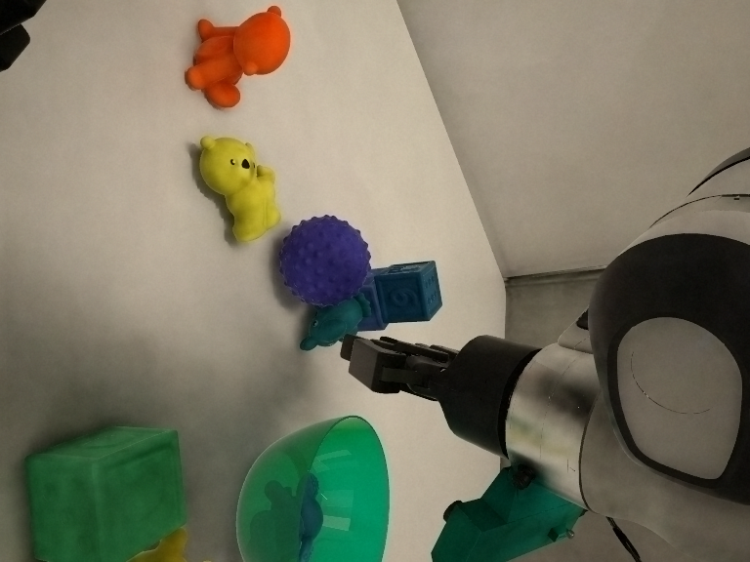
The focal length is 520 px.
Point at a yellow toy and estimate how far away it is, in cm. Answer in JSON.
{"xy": [218, 159], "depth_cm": 38.8}
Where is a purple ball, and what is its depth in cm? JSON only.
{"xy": [317, 271], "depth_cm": 44.7}
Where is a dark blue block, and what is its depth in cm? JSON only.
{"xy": [420, 299], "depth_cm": 54.1}
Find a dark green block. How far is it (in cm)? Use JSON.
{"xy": [79, 507], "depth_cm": 25.4}
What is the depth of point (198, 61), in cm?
41.0
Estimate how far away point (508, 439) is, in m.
0.298
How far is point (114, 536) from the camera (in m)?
0.255
